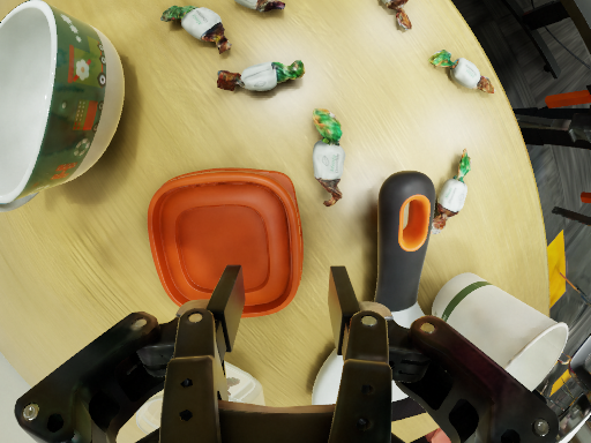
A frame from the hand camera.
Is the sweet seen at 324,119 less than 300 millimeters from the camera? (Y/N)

Y.

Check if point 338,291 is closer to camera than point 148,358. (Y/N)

N.

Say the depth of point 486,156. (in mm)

I'd say 172 millimeters.

